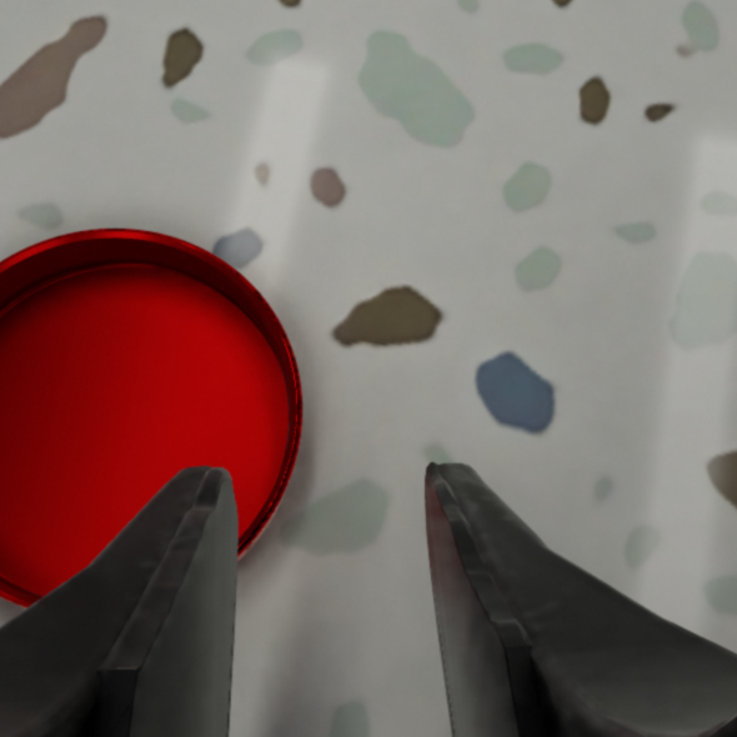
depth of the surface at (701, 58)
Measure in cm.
23.3
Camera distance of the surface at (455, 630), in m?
0.126
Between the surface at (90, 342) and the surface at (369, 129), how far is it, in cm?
6.6
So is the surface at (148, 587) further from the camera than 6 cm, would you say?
Yes.
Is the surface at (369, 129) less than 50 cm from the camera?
Yes.
